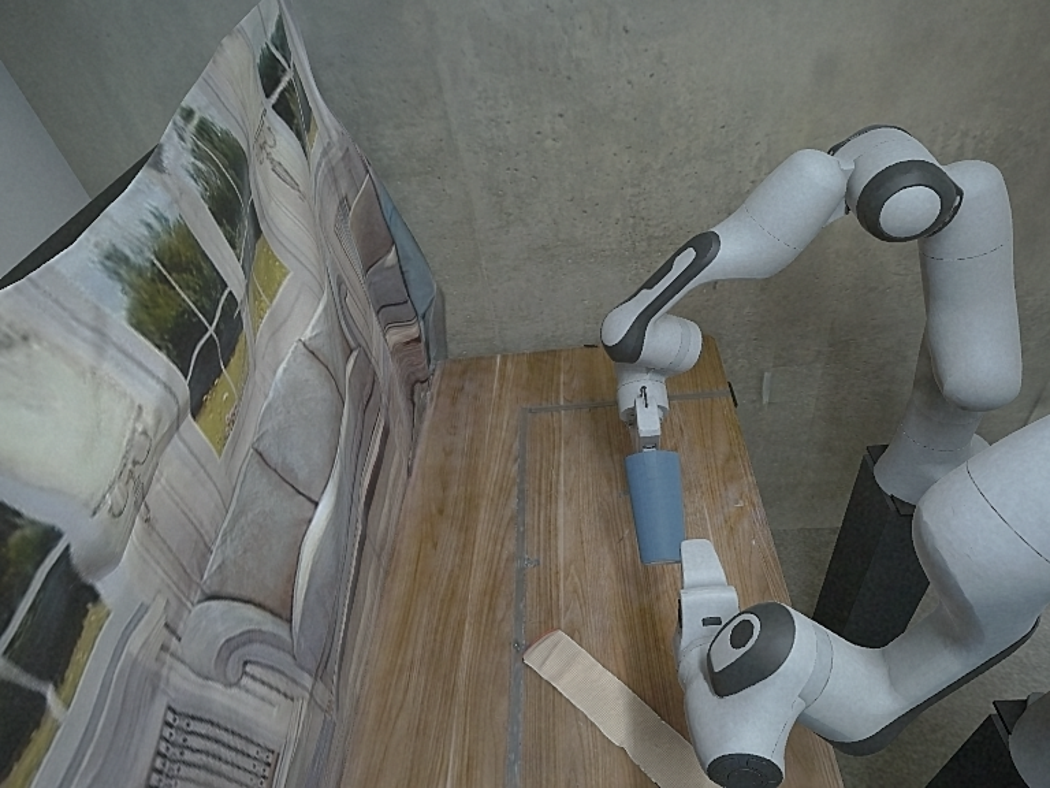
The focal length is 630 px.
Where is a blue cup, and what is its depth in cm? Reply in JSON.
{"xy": [659, 500], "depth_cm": 97.3}
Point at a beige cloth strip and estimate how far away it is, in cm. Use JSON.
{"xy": [643, 746], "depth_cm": 94.7}
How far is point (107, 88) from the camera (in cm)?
129.5
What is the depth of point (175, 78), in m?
1.274
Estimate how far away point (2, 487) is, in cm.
42.3
